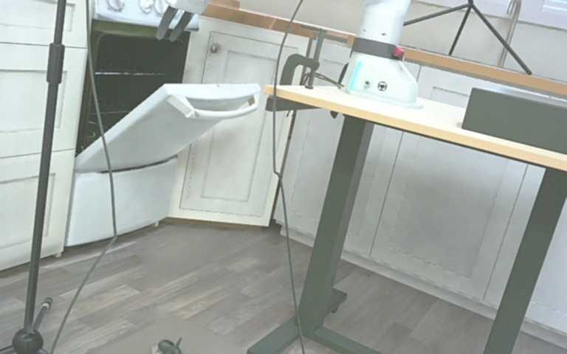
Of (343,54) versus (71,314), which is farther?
(343,54)

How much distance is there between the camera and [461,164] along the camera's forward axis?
2.129 m

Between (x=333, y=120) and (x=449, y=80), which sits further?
(x=333, y=120)

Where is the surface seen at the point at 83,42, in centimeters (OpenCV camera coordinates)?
(-56.6, -38.1, 170.8)

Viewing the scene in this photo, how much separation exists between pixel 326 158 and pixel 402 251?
1.517 feet

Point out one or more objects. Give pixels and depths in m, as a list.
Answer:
- oven door (167,135): 1.899 m

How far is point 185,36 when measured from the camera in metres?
2.147

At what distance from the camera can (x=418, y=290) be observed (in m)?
2.340

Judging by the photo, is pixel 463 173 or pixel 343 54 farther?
pixel 343 54

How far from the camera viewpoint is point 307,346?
1.772 m

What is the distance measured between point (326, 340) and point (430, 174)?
79.1 cm

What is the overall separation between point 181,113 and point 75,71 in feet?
1.042

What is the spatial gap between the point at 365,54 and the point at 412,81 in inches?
5.24

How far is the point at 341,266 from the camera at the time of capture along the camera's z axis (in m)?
2.411

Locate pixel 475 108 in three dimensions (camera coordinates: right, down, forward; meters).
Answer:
(0.390, -0.139, 1.231)

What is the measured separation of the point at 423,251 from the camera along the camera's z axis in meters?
2.237

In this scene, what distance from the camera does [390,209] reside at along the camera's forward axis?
2266 millimetres

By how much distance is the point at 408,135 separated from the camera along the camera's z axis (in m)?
2.195
